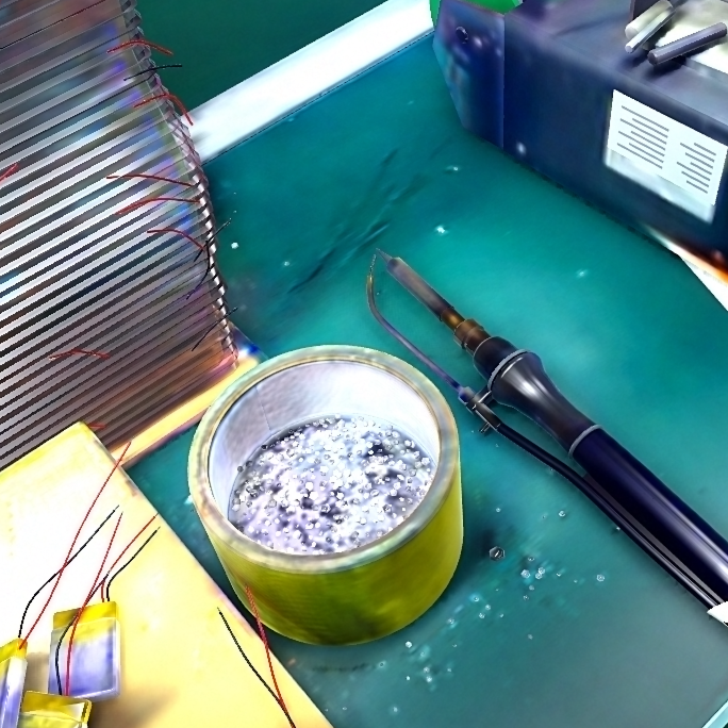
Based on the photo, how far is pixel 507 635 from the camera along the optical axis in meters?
0.316

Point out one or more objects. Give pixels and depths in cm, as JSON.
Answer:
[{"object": "black soldering iron", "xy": [675, 543], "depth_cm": 31.7}, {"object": "battery", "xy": [56, 726], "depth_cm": 26.1}, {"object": "yellow round cup", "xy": [378, 596], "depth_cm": 29.6}]

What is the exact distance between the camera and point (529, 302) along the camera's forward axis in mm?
409

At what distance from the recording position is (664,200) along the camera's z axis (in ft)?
1.306

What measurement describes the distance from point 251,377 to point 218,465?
32 millimetres

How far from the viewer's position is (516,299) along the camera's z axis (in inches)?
16.16

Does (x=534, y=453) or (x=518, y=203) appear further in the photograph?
(x=518, y=203)

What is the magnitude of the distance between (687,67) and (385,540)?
8.91 inches

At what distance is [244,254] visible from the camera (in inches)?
17.58

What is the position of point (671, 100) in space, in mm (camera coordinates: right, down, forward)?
(118, -101, 364)

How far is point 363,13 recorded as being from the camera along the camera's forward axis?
584 millimetres

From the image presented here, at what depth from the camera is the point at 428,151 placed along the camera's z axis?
480 mm

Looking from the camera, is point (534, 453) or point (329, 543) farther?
point (534, 453)

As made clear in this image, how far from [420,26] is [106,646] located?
405 mm

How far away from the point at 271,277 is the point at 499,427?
13.6 centimetres

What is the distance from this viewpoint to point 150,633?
0.285 meters

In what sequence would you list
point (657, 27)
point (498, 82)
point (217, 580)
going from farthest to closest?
point (498, 82)
point (657, 27)
point (217, 580)

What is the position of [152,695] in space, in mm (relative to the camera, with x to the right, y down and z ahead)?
(-61, 95, 273)
